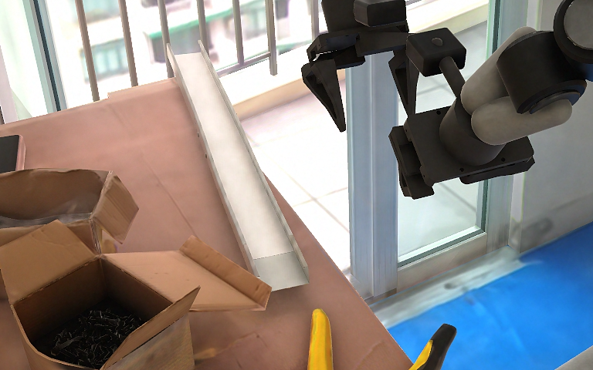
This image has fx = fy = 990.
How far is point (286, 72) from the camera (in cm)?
285.6
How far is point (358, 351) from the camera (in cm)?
87.5
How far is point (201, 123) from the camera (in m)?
1.234
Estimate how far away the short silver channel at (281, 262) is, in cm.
92.1
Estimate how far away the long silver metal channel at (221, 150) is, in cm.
114.1
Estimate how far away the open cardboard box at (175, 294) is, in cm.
83.6
